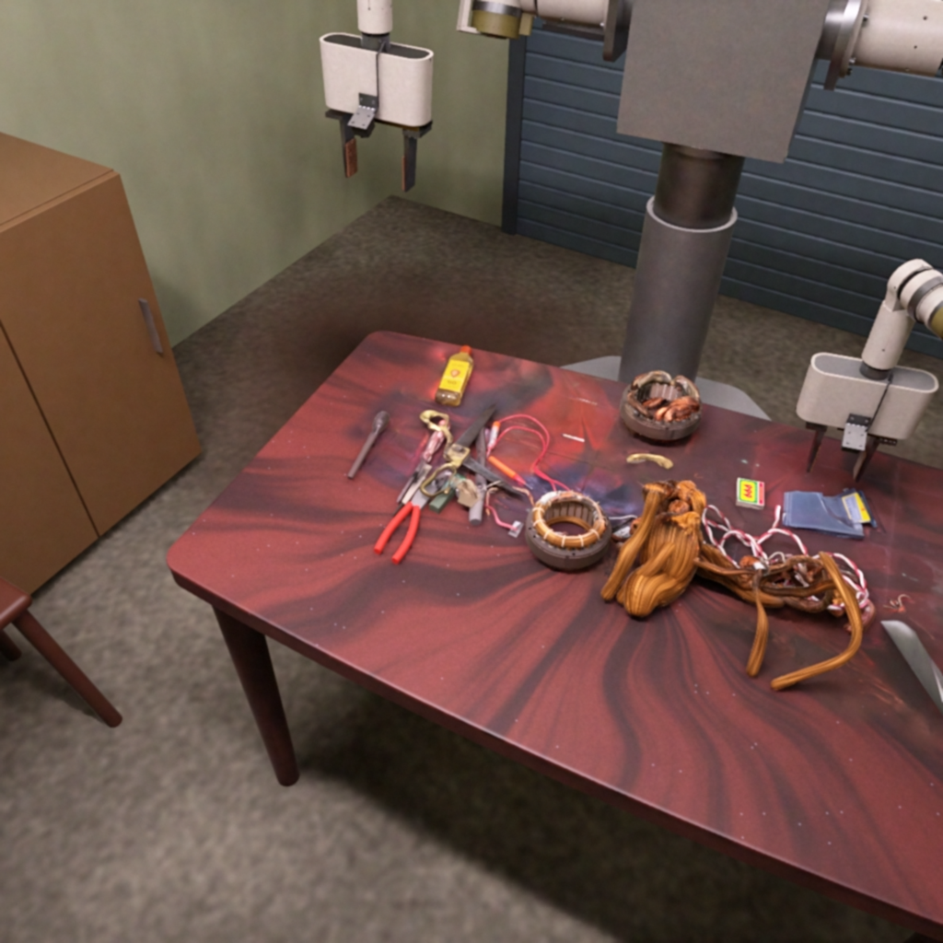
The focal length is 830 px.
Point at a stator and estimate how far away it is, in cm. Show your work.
Location: (595, 516)
Edge pixels: (527, 516), (609, 544)
Size in pixels = √((609 - 527)² + (544 - 516)²) = 87 px
Physical size ≈ 12.0 cm
Distance from the camera = focal length × physical size / size in pixels = 830 × 12.0 / 87 = 114.5 cm
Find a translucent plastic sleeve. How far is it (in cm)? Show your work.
Location: (798, 510)
Edge pixels: (783, 513), (872, 513)
Size in pixels = 872 - 783 = 89 px
Physical size ≈ 12.8 cm
Distance from the camera = focal length × physical size / size in pixels = 830 × 12.8 / 89 = 119.4 cm
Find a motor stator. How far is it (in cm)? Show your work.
Location: (654, 384)
Edge pixels: (621, 397), (701, 416)
Size in pixels = √((701 - 621)² + (416 - 397)²) = 82 px
Physical size ≈ 12.9 cm
Distance from the camera = focal length × physical size / size in pixels = 830 × 12.9 / 82 = 130.6 cm
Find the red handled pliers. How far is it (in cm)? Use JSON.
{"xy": [418, 506], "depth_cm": 121.8}
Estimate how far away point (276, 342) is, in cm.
273.6
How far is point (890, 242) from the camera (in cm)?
257.0
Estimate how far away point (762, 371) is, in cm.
265.7
